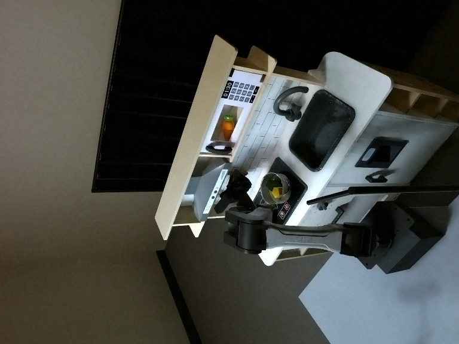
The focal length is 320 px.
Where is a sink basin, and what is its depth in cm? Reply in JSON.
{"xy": [314, 153], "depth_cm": 116.4}
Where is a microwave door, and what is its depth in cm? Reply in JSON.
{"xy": [237, 112], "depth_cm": 98.2}
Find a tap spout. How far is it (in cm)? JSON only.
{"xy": [280, 113], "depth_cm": 110.9}
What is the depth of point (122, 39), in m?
1.524
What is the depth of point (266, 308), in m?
2.101
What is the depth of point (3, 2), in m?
1.696
